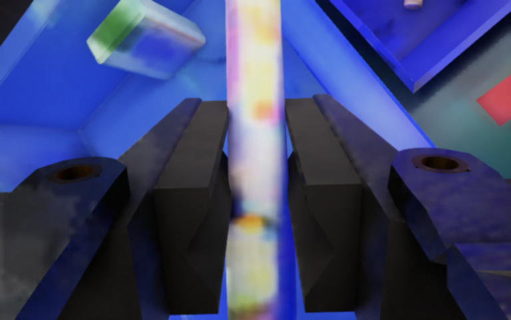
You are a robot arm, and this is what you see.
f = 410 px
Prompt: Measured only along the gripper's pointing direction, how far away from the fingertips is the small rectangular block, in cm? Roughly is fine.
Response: 12

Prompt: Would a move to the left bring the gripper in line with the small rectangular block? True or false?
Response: True.

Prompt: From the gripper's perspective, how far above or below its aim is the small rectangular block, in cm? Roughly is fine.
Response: 2 up

